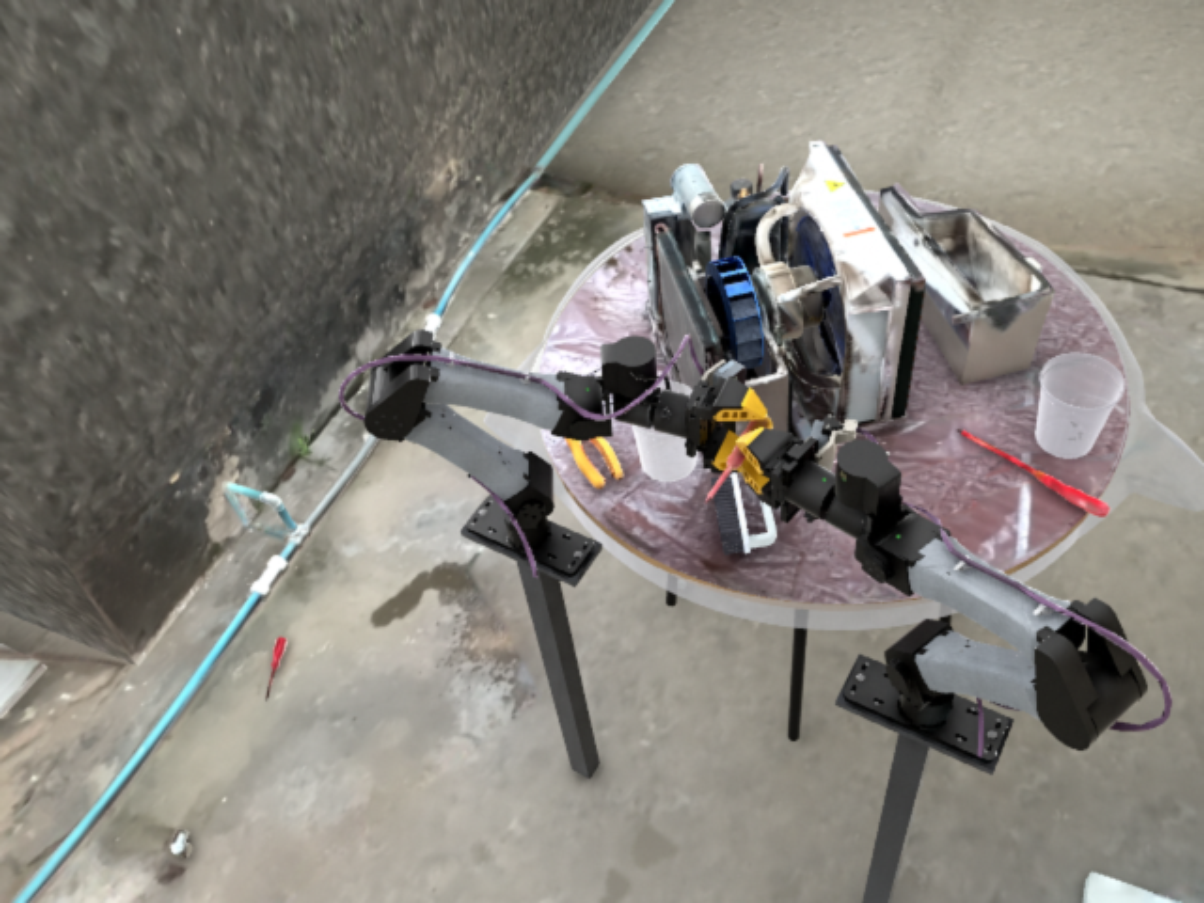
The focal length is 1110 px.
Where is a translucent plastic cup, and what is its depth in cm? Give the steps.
Pixel: (1086, 377)
Endpoints: (1075, 458), (1085, 353)
Size in the image = √((1085 - 1075)² + (458 - 353)²) = 105 px
Actual size ≈ 15.9 cm
Depth = focal length × actual size / size in the image = 1110 × 15.9 / 105 = 168.1 cm
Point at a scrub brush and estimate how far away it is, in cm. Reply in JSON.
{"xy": [736, 527], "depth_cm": 161.5}
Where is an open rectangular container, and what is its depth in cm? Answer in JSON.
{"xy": [986, 332], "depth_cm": 174.5}
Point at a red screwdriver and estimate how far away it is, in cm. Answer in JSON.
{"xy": [1082, 499], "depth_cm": 162.8}
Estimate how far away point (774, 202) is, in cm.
182.8
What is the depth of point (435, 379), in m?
1.394
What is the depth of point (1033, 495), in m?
1.666
